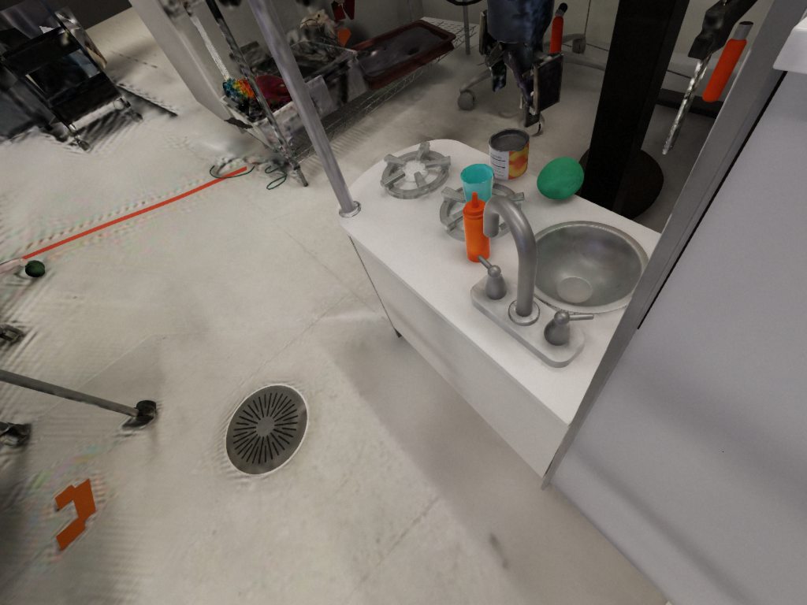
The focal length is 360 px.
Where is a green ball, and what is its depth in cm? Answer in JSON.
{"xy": [552, 182], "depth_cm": 54.8}
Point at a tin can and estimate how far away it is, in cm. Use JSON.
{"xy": [511, 168], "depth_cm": 61.6}
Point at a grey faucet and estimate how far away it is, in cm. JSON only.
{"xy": [522, 224], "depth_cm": 36.2}
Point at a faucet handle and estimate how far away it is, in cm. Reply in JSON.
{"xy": [558, 334], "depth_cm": 41.5}
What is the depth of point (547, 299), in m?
0.48
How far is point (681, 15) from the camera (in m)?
0.52
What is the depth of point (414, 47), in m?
1.72
